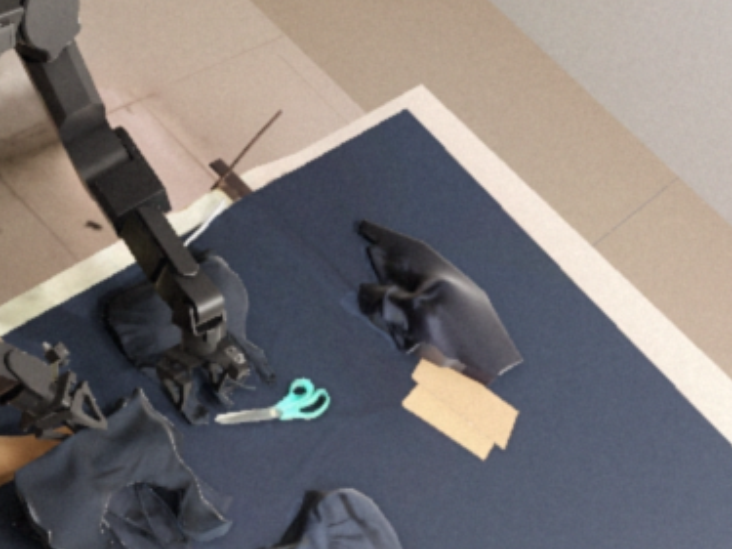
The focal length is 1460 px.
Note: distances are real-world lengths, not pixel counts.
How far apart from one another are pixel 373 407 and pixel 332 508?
28.7cm

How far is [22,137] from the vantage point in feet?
12.610

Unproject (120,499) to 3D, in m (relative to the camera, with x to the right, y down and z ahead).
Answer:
(-0.380, 0.347, 2.253)

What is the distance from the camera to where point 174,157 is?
4066 mm

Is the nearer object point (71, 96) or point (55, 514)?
point (55, 514)

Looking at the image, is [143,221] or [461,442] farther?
[461,442]

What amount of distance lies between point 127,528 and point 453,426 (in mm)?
716

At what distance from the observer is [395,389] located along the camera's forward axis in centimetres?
270.2

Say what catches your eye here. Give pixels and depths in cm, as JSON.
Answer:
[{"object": "teal handled scissors", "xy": [293, 403], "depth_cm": 255.9}]

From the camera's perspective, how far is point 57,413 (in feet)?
7.049

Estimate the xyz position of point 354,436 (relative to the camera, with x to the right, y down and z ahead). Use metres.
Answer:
(-0.021, 0.286, 2.583)

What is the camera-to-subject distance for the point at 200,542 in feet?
7.534

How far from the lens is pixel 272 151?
14.015ft

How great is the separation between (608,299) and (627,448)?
395 mm

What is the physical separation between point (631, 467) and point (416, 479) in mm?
511

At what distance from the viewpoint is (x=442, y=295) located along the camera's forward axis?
2757 mm

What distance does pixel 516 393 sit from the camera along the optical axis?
2846 mm

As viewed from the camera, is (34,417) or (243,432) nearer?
(34,417)
